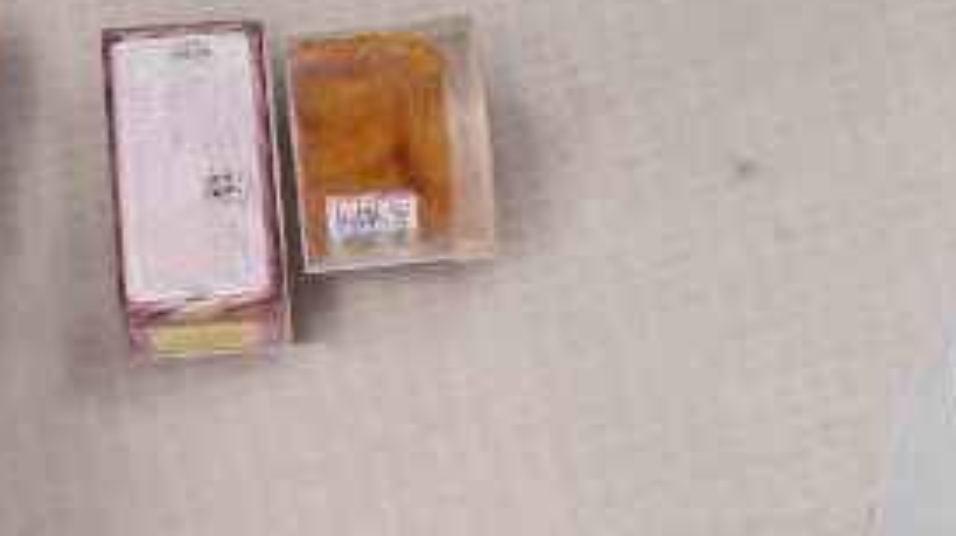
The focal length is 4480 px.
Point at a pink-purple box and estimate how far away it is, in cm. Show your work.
Pixel: (166, 173)
Edge pixels: (182, 25), (208, 353)
Apparent size = sqrt((208 - 182)^2 + (353 - 25)^2) = 329 px
Actual size ≈ 11.1 cm
Distance from the camera = focal length * actual size / apparent size = 4480 * 11.1 / 329 = 151.1 cm
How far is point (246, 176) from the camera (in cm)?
149.3
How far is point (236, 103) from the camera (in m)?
1.50
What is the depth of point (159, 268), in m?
1.48
